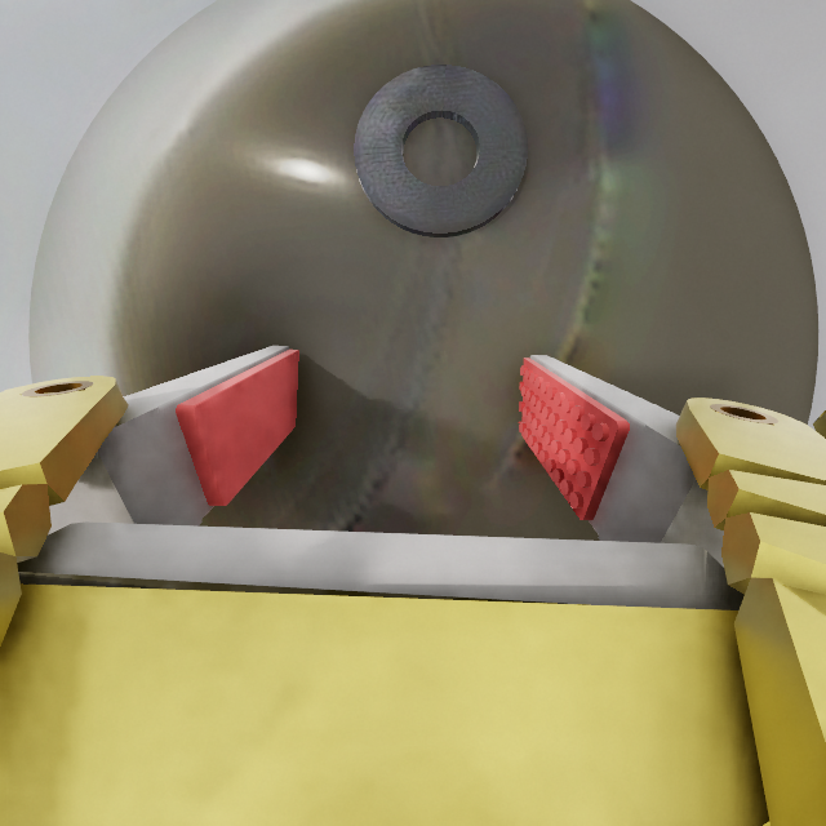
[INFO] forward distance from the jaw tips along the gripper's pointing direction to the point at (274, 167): 0.8 centimeters
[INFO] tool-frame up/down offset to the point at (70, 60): Up 8.9 centimeters
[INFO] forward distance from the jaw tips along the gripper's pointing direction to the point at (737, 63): 2.0 centimeters
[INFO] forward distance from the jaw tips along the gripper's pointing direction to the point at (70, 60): 1.1 centimeters
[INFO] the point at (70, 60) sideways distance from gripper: Left 9.8 centimeters
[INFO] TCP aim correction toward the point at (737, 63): Right 9.9 centimeters and up 9.1 centimeters
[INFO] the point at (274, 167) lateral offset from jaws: Left 4.3 centimeters
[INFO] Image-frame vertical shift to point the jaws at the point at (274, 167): Up
